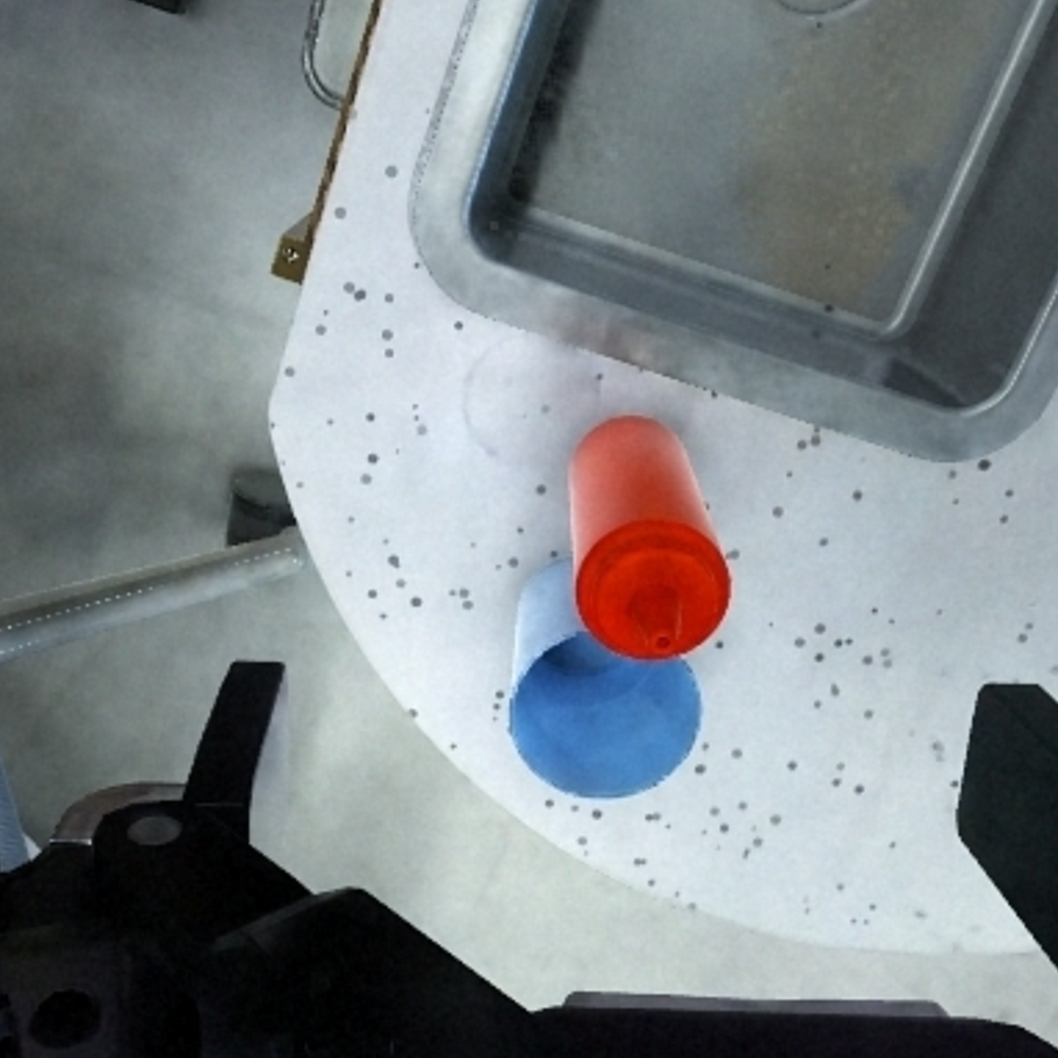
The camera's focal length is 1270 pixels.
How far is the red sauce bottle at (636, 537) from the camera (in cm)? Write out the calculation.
True span ≈ 3.3 cm
Opposite edges: (573, 541), (714, 533)
Apparent span = √((714 - 573)² + (541 - 533)²) = 141 px
Depth = focal length · true span / apparent span = 1270 · 3.3 / 141 = 29.7 cm
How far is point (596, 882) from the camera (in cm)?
106.6
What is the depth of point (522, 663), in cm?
32.0
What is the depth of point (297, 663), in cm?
100.4
